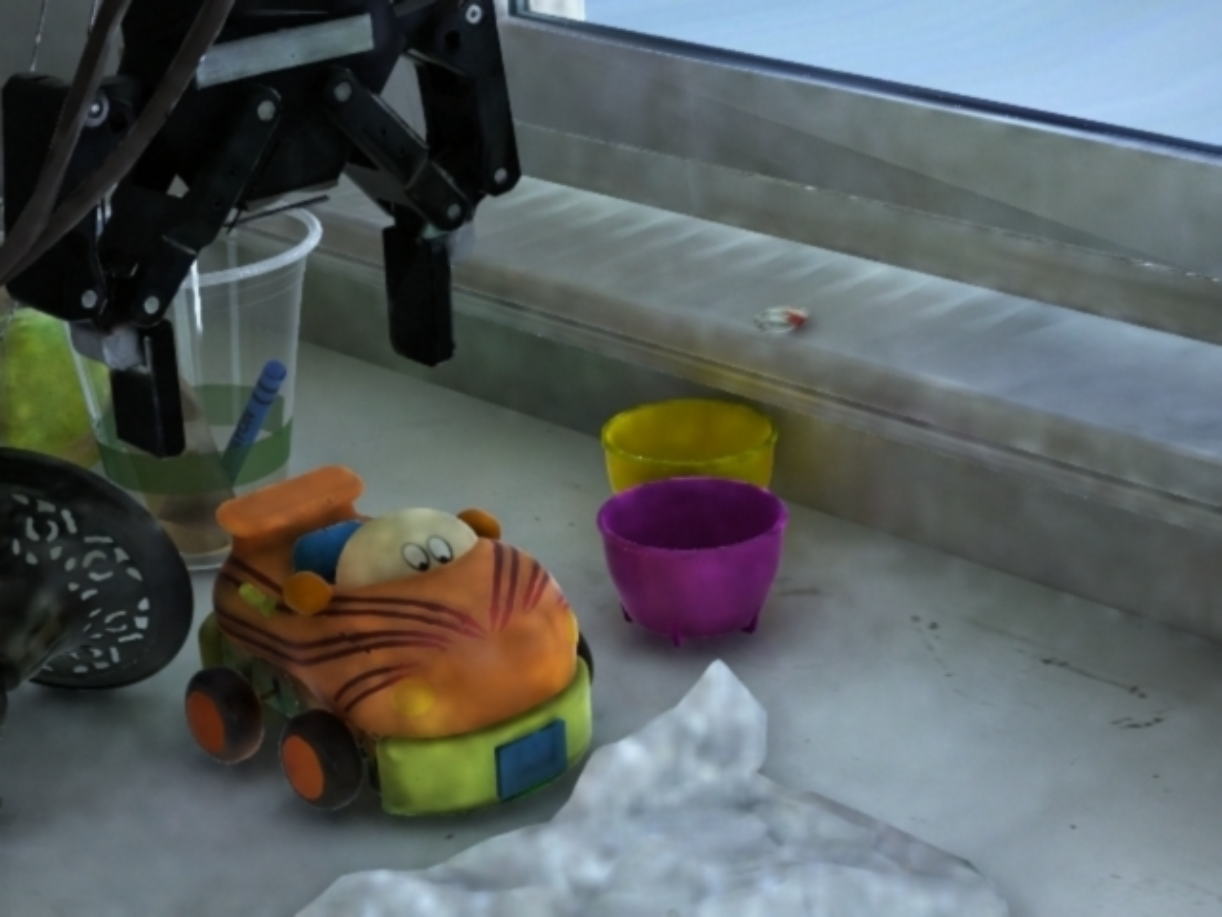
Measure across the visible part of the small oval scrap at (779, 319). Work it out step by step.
True size: about 1.7 cm
Endpoints: (754, 319), (805, 319)
Size in the image = 805 - 754 = 51 px
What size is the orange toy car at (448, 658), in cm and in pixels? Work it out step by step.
True size: about 11.6 cm
Endpoints: (208, 617), (591, 683)
Size in the image = sqrt((591 - 208)^2 + (683 - 617)^2) = 389 px
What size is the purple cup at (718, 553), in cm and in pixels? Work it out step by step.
True size: about 5.4 cm
Endpoints: (609, 574), (782, 542)
Size in the image = sqrt((782 - 609)^2 + (574 - 542)^2) = 176 px
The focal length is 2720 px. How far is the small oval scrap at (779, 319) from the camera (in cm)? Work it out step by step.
Distance from the camera = focal length * true size / size in the image = 2720 * 1.7 / 51 = 90.7 cm
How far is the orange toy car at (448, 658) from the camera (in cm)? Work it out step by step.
Distance from the camera = focal length * true size / size in the image = 2720 * 11.6 / 389 = 81.1 cm
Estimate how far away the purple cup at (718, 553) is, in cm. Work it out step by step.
Distance from the camera = focal length * true size / size in the image = 2720 * 5.4 / 176 = 83.5 cm
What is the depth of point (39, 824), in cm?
75.4
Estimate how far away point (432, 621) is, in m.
0.741
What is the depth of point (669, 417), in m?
0.934
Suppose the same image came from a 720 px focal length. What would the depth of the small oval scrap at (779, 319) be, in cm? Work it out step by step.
Distance from the camera = focal length * true size / size in the image = 720 * 1.7 / 51 = 24.0 cm
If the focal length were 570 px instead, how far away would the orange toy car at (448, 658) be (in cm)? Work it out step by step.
Distance from the camera = focal length * true size / size in the image = 570 * 11.6 / 389 = 17.0 cm
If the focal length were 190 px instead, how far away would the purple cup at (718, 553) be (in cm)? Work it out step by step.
Distance from the camera = focal length * true size / size in the image = 190 * 5.4 / 176 = 5.8 cm
